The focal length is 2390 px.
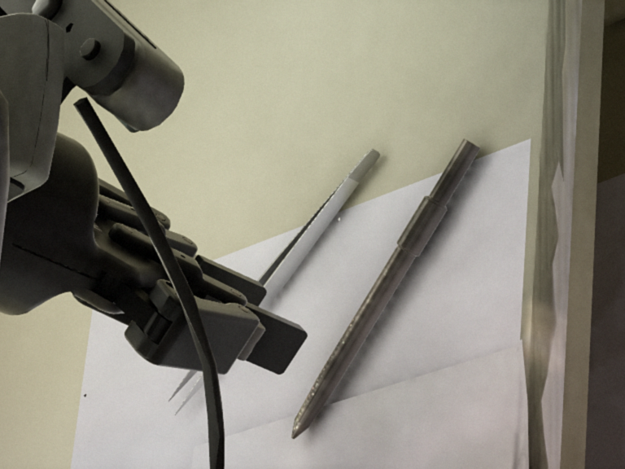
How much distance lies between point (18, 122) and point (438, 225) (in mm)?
245

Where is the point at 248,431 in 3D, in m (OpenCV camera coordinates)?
(-0.029, 0.088, 1.072)

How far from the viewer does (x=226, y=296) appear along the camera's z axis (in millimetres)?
979

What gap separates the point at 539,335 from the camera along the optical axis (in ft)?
3.17

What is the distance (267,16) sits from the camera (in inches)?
46.56

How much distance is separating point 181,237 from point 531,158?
0.501 ft

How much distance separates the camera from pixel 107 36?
34.51 inches

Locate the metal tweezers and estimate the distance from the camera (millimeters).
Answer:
[335,202], 1079 millimeters

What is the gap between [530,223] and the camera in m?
0.98

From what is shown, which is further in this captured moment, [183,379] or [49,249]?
[183,379]

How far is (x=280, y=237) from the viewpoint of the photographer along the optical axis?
1.11 m

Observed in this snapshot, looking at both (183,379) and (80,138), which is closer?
(183,379)

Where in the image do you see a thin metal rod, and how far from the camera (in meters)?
(312, 405), 1.032 meters

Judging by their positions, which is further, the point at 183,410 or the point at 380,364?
the point at 183,410

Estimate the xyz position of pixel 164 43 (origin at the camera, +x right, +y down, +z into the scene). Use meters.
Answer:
(-0.077, -0.099, 1.245)

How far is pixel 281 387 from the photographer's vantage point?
3.509 feet

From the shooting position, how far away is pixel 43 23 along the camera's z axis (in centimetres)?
86.6

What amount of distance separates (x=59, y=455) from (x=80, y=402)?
2.8 centimetres

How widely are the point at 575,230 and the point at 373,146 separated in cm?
10.1
